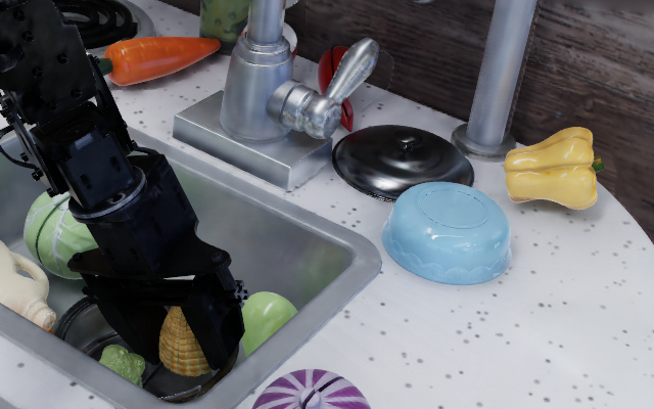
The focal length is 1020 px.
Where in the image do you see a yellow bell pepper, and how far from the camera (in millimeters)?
(574,172), 615 millimeters

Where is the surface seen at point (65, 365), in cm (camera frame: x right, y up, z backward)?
(-12.3, -7.6, -47.8)

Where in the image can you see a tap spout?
(258, 32)

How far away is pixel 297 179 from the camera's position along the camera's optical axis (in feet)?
2.075

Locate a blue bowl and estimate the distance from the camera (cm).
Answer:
(452, 253), 56.2 cm

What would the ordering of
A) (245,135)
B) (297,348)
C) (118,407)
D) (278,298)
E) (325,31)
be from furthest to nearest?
(325,31)
(245,135)
(278,298)
(297,348)
(118,407)

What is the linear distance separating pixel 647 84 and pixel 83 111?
0.358 meters

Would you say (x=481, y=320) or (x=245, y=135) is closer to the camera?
(x=481, y=320)

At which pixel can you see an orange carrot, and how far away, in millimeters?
(160, 55), 709 millimeters

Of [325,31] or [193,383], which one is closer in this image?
[193,383]

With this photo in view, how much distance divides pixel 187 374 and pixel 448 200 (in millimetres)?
179

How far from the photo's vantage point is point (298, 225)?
1.960 ft

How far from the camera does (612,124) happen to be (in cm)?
67.0

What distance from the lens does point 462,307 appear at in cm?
55.4

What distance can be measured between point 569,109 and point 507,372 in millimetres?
235

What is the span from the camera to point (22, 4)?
39.8cm

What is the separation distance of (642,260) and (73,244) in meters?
0.339

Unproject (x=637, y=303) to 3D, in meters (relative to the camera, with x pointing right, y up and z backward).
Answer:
(0.176, -0.056, -0.576)

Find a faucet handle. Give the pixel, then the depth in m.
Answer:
(351,70), 0.621 m

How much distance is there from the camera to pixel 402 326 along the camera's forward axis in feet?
1.753

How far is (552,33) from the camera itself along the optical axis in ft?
2.184

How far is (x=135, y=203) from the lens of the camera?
0.492 meters
